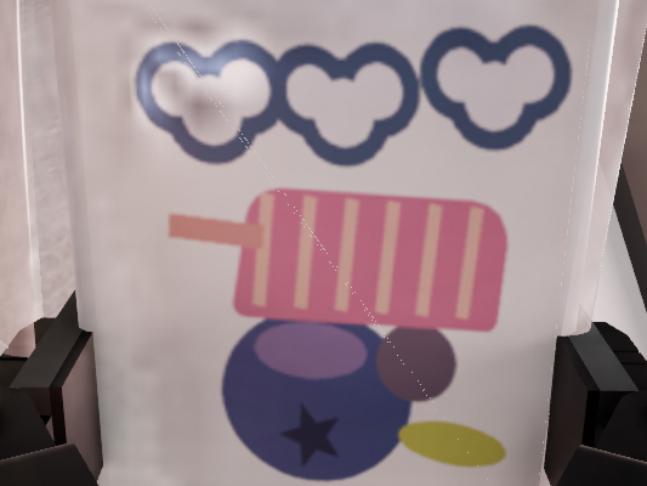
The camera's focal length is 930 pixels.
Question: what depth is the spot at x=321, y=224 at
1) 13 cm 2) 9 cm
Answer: 1

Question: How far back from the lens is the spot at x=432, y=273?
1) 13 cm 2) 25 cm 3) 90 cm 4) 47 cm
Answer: 1

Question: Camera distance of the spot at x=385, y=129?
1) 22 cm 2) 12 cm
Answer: 2

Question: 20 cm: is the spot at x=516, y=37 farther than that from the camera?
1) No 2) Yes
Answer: 1

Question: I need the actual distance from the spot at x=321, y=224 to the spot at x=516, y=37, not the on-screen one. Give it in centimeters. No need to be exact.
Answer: 4 cm.

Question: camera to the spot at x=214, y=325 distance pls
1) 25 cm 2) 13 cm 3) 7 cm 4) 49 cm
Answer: 2

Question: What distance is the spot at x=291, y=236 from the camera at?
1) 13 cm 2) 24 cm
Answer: 1

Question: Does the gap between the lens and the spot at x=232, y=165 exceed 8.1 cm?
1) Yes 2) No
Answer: 1

